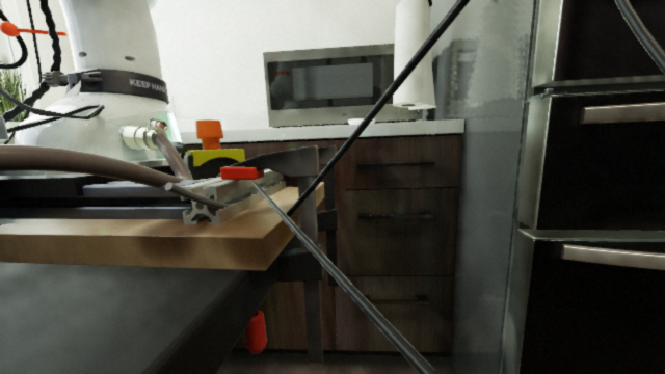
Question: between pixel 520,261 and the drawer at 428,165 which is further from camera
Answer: the drawer at 428,165

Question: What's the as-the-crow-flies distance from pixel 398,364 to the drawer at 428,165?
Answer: about 741 mm

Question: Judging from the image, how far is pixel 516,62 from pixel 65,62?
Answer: about 2010 mm

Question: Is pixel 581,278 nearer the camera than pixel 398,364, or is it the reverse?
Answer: pixel 581,278

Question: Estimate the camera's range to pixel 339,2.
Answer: about 1235 mm

